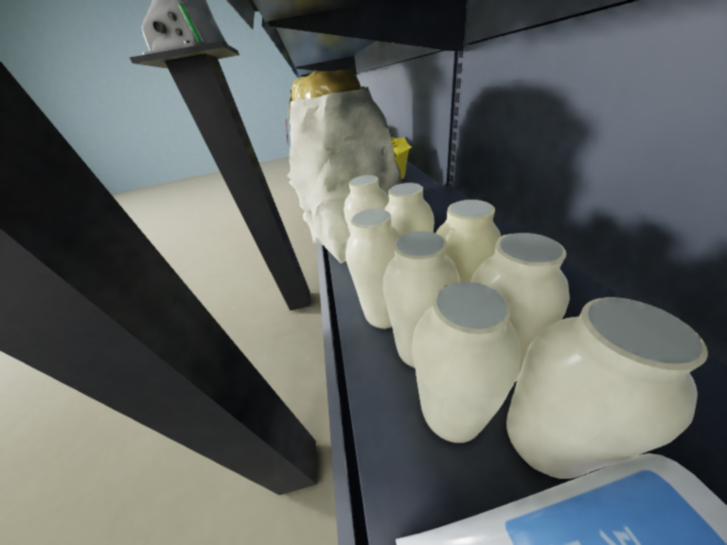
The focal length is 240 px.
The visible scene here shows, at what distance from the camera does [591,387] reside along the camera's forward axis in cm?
11.6

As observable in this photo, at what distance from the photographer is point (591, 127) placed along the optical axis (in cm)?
28.9

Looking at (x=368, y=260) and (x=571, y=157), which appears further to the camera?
(x=571, y=157)

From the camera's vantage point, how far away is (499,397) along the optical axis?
0.141m

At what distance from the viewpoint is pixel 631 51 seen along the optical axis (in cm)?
23.8

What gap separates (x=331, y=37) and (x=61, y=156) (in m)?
0.716

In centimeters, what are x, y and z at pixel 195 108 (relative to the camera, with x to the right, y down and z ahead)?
(-51.1, -50.0, 73.6)

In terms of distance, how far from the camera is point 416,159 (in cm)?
82.1

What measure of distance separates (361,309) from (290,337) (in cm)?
93.5

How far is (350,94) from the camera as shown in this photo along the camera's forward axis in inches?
13.87

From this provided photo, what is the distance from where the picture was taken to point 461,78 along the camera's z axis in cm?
50.2

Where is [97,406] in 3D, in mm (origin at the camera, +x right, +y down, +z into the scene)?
(-1147, 577, 1041)

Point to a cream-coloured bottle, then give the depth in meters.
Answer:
(459, 367), 0.135 meters

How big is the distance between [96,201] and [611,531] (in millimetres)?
462

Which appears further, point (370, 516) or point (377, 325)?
point (377, 325)

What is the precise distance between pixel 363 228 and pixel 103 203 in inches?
11.37

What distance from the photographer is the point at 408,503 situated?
184 millimetres

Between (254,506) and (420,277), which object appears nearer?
(420,277)
